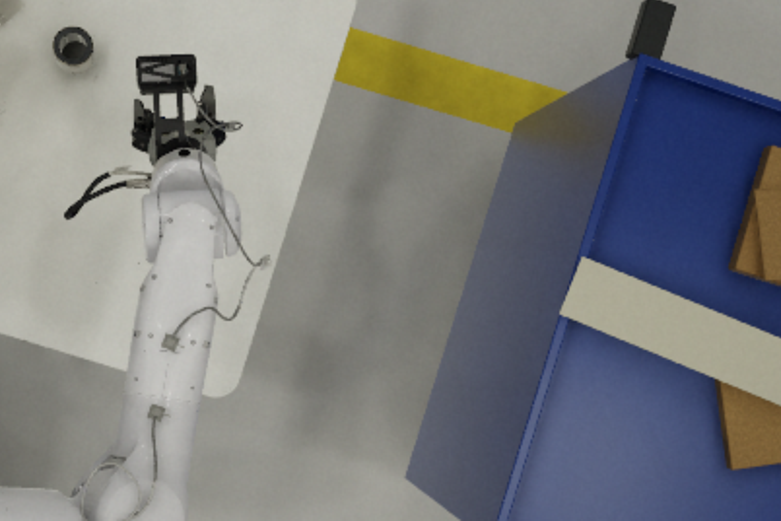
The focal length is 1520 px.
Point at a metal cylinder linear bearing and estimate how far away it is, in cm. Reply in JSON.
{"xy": [68, 65], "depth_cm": 195.8}
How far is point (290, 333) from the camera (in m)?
2.754
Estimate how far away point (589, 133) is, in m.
2.112
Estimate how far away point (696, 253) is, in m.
1.994
